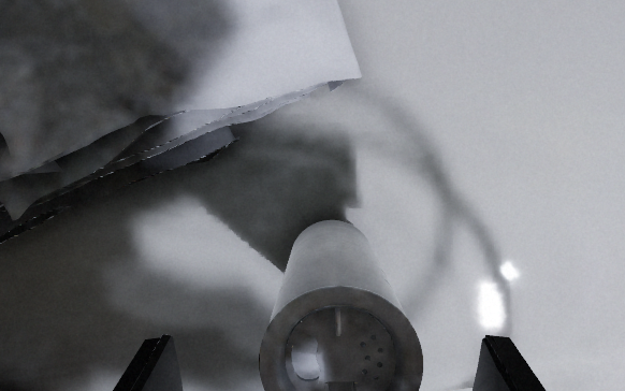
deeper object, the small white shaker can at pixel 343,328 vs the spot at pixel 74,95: The spot at pixel 74,95
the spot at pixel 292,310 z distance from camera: 0.093 m
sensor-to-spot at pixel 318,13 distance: 0.139 m
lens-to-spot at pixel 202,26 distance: 0.128 m
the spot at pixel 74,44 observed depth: 0.120 m
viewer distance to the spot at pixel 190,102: 0.136 m
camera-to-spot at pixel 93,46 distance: 0.122 m
